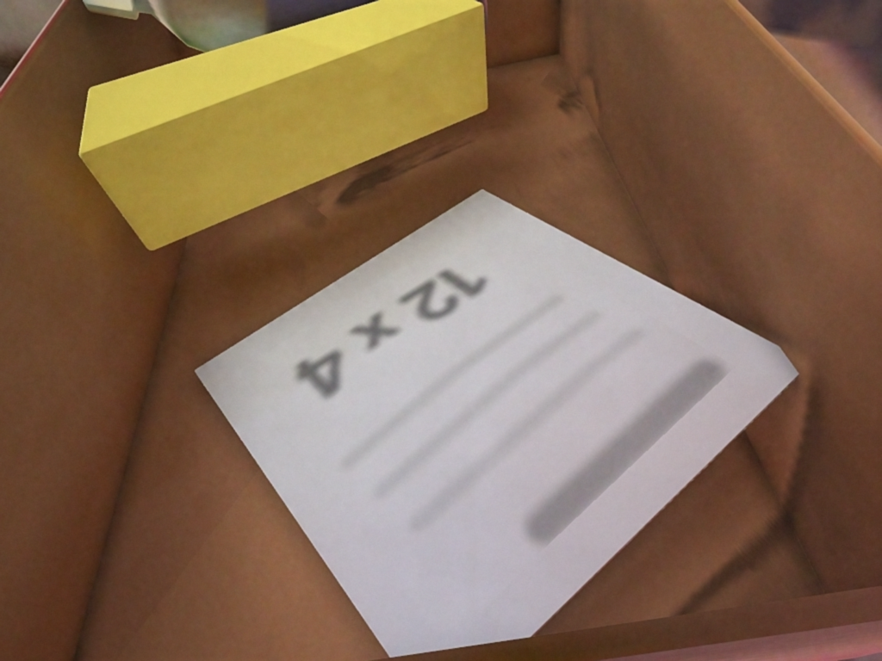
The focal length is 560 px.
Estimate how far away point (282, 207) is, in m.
0.29
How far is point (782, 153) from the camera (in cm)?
13.6
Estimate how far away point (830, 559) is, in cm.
15.0
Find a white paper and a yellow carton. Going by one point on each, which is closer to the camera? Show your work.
White paper: at (458, 363), depth ~ 18.8 cm
Yellow carton: at (420, 71), depth ~ 22.0 cm
Compare the depths: 18.8 < 22.0
Closer to the camera: white paper
